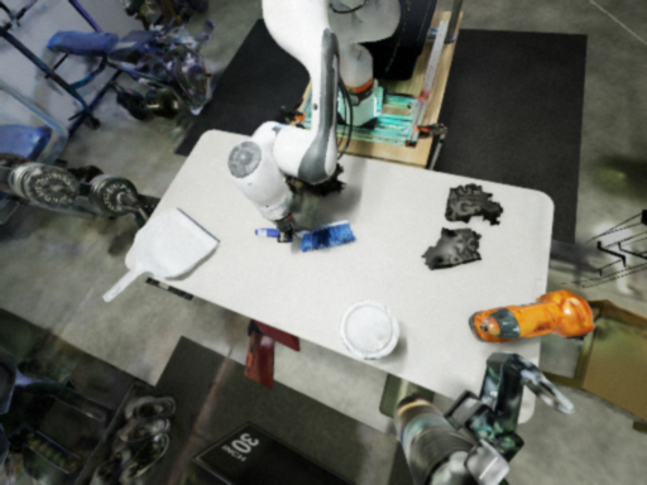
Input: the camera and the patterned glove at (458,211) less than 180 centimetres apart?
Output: yes
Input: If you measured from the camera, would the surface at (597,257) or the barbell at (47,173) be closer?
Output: the barbell at (47,173)
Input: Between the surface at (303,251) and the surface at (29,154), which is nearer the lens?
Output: the surface at (303,251)
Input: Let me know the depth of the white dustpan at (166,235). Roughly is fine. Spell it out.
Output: eighty-nine centimetres
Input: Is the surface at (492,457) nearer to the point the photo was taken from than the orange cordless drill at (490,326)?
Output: yes
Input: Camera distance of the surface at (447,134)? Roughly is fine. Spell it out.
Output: one hundred eighty-eight centimetres
